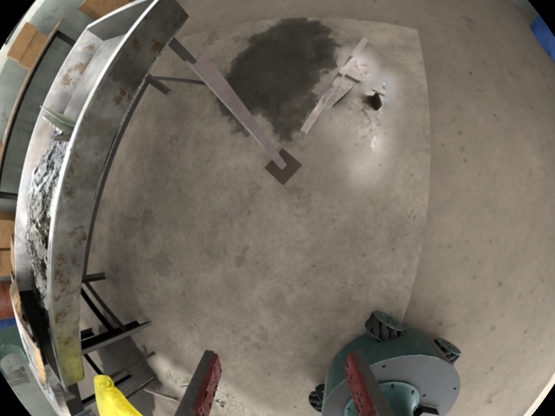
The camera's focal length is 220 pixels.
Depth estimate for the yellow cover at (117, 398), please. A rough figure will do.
approx. 53 cm
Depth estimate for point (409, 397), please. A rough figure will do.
approx. 41 cm
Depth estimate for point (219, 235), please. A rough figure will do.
approx. 93 cm
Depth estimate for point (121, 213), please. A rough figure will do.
approx. 112 cm
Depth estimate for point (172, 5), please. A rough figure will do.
approx. 37 cm
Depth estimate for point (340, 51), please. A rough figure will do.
approx. 86 cm
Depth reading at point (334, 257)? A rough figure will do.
approx. 81 cm
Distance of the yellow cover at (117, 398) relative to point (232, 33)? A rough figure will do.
approx. 198 cm
